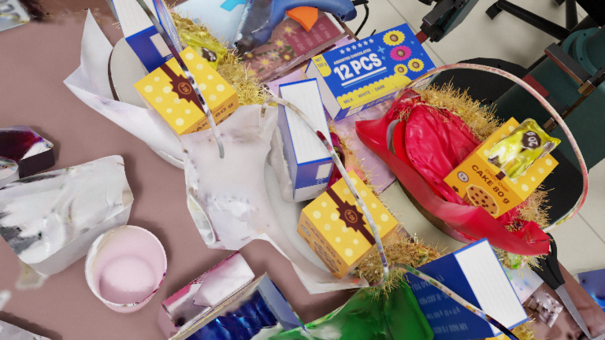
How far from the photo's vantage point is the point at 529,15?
201.8 centimetres

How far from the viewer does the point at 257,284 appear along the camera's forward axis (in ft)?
2.50

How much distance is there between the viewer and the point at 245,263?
71.3 cm

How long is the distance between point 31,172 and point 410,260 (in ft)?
1.66

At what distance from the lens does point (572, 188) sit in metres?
1.59

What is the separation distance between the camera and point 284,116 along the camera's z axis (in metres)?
0.69

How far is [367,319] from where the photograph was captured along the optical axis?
788mm

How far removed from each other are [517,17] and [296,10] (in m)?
1.29

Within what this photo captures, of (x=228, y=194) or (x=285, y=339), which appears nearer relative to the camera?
(x=285, y=339)

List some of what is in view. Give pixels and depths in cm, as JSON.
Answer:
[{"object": "orange cake box", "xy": [499, 187], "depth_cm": 79.5}, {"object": "pink box", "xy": [219, 279], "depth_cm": 69.9}]

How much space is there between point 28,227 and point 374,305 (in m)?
0.43

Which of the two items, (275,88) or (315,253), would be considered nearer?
(315,253)

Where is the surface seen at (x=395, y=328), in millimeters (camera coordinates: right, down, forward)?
(119, 204, 808)

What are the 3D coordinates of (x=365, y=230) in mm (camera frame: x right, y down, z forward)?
(73, 70, 731)

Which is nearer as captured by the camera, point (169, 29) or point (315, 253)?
point (169, 29)

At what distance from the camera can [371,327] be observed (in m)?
0.78

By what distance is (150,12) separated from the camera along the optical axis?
2.083ft

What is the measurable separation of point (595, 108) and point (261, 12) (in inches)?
19.26
